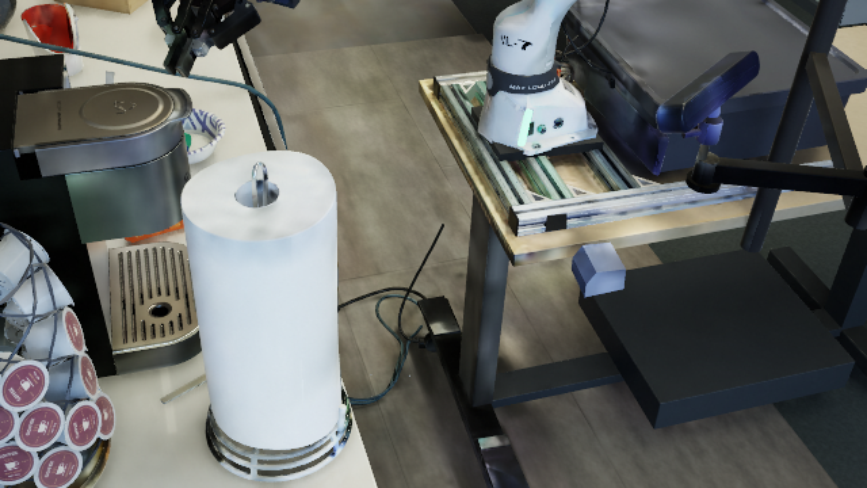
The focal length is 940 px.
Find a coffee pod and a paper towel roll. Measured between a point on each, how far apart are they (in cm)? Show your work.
Coffee pod: pixel (90, 389), depth ≈ 97.0 cm
Paper towel roll: pixel (271, 296), depth ≈ 87.4 cm
Difference in the image plane ≈ 22.8 cm
Depth difference = 97.0 − 87.4 = 9.6 cm
Distance = √(difference in the image plane² + depth difference²) = √(22.8² + 9.6²) = 24.7 cm
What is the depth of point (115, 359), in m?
1.117
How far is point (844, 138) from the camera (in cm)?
122.9
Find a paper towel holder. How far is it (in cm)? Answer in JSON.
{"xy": [347, 415], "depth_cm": 107.4}
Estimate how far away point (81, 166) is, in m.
0.952
